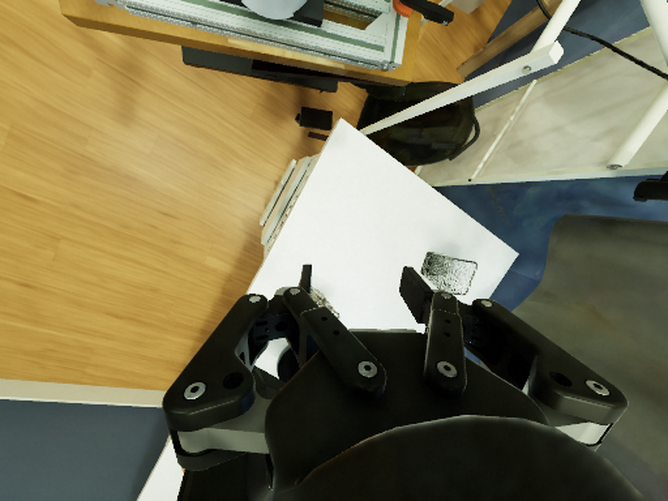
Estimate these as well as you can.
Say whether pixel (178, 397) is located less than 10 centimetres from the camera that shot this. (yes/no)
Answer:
yes
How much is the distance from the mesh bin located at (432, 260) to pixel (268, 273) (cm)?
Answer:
45.1 centimetres
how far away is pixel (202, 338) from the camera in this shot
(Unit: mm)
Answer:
1352 millimetres
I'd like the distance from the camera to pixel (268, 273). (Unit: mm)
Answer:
591 millimetres
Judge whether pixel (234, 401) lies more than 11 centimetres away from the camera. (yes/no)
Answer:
no
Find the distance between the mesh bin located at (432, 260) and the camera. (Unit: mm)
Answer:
668 millimetres
